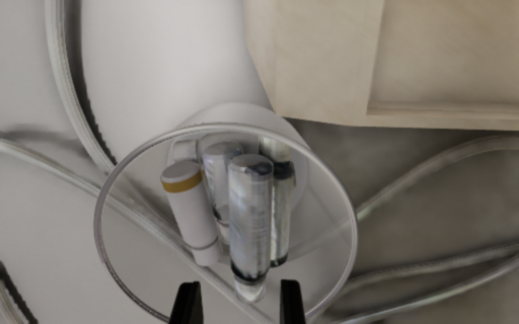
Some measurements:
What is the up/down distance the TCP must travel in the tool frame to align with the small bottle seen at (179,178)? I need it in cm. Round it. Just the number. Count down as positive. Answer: -2
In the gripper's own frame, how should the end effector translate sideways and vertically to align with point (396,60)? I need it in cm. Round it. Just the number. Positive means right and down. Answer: (8, -7)
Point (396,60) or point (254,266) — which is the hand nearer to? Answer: point (254,266)
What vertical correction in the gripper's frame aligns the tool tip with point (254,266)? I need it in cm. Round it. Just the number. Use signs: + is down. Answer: 2
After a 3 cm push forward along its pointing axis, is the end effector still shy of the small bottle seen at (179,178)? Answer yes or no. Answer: yes
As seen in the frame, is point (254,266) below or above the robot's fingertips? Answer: above
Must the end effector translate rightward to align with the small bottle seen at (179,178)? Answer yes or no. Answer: no
